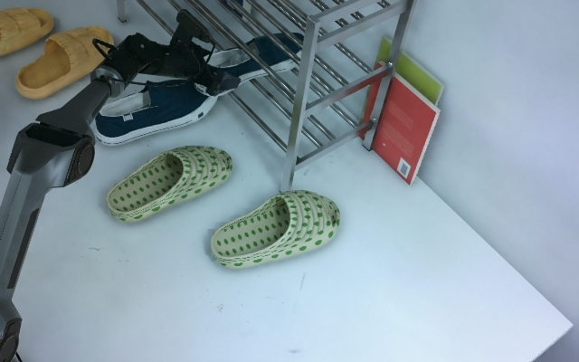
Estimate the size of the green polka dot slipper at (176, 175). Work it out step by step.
Real size ≈ 25.2 cm
Opposite edges: (106, 206), (227, 153)
Size in the image = sqrt((227 - 106)^2 + (206 - 153)^2) = 132 px
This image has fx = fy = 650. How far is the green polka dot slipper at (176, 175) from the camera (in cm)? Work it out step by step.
Distance from the camera = focal length * real size / size in the image = 650 * 25.2 / 132 = 124.1 cm
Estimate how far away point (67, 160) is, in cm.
90.9
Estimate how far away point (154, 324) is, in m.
1.052
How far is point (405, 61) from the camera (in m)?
1.179
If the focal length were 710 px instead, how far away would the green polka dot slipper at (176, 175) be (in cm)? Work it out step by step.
Distance from the camera = focal length * real size / size in the image = 710 * 25.2 / 132 = 135.5 cm
